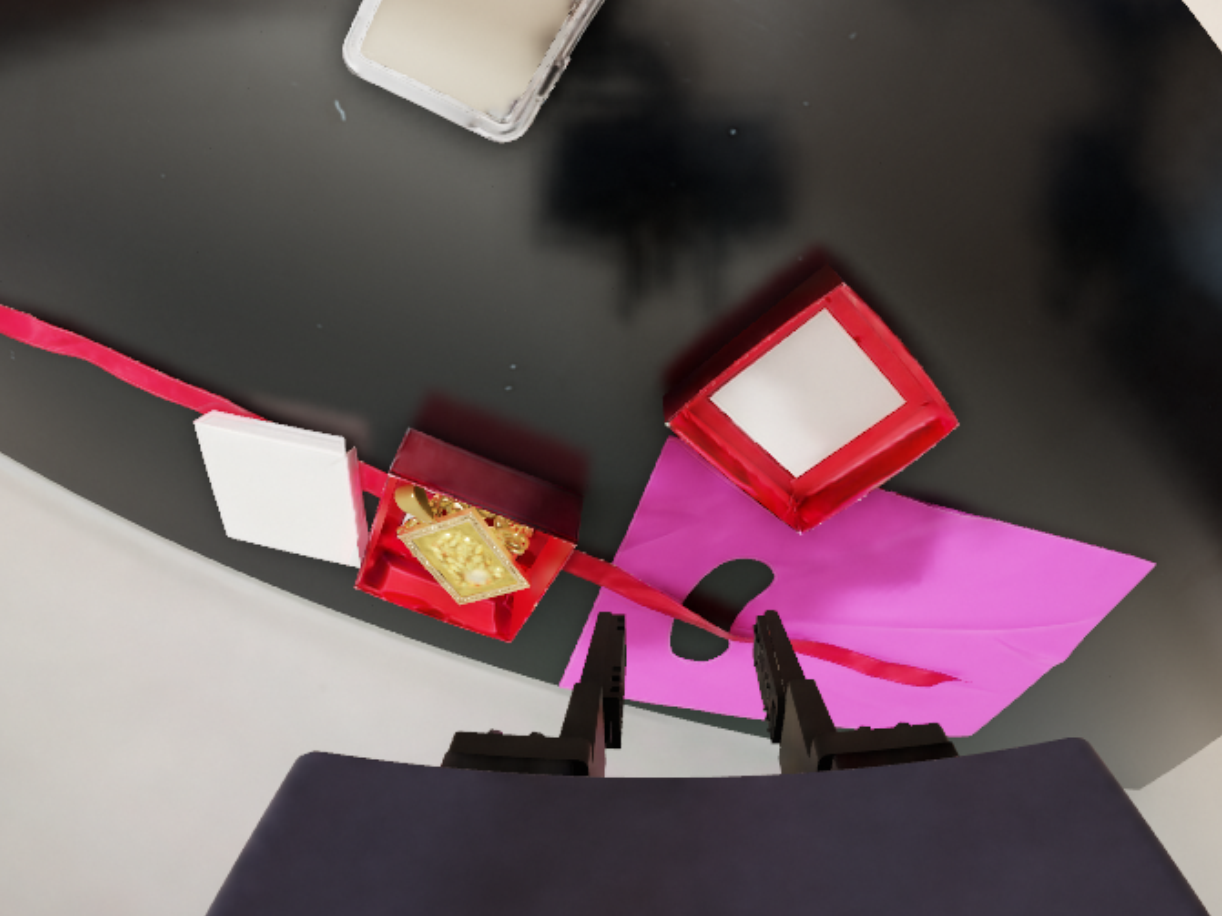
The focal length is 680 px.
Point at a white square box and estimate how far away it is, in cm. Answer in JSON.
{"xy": [252, 465], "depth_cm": 25.4}
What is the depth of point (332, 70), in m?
0.17
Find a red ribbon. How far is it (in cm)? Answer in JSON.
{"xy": [6, 321], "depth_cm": 21.2}
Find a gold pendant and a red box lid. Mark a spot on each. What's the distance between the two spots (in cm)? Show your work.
Gold pendant: at (452, 536), depth ≈ 26.6 cm
Red box lid: at (745, 408), depth ≈ 25.2 cm
Difference in the image plane ≈ 12.7 cm
Depth difference = 26.6 − 25.2 = 1.4 cm
Distance = √(difference in the image plane² + depth difference²) = √(12.7² + 1.4²) = 12.8 cm
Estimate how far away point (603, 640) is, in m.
0.17
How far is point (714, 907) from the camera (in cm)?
7.5
